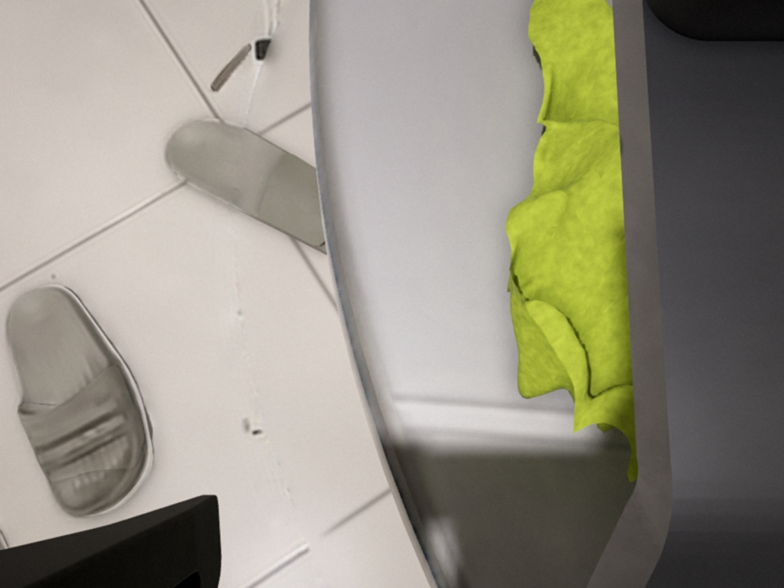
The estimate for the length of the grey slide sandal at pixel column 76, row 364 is 0.279 m.
